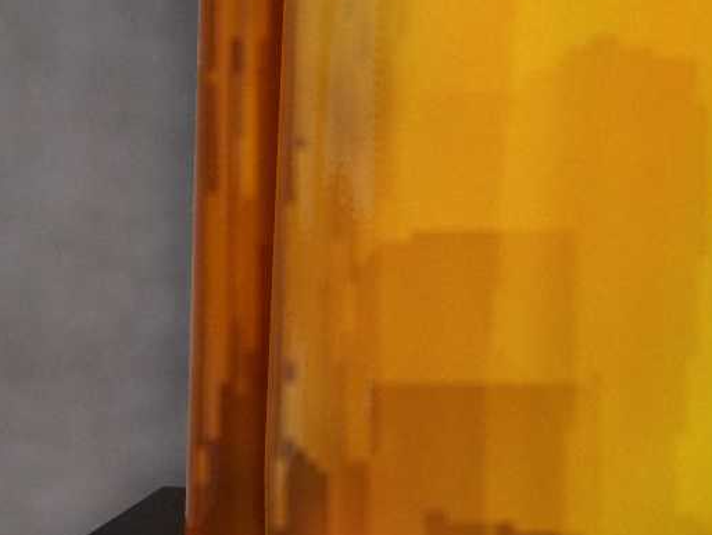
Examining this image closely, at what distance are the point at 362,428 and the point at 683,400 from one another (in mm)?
18

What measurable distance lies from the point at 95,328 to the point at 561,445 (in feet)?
0.243

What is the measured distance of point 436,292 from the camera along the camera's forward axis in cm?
7.2

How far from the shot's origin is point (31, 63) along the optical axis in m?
0.129

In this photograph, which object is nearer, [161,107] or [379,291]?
[379,291]

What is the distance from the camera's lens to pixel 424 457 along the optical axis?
74mm

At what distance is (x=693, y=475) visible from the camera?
0.244 ft

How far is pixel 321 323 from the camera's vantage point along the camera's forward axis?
7.3 cm

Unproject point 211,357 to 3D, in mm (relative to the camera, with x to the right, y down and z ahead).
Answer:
(-9, 6, 79)

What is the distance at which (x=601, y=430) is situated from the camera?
7.3 centimetres

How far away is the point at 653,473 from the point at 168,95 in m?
0.073

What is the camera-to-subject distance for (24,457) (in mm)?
139

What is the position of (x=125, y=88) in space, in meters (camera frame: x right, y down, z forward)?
(-0.023, -0.018, 0.130)

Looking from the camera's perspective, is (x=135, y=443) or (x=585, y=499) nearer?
(x=585, y=499)

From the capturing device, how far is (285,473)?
7.7 cm

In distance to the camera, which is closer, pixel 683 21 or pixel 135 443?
pixel 683 21

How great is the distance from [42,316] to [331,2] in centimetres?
7.5

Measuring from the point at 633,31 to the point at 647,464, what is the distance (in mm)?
25

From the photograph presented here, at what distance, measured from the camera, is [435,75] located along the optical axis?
6.9 centimetres

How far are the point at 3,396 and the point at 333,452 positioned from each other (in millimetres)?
72

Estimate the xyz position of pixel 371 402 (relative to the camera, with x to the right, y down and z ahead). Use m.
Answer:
(0.001, 0.008, 0.073)
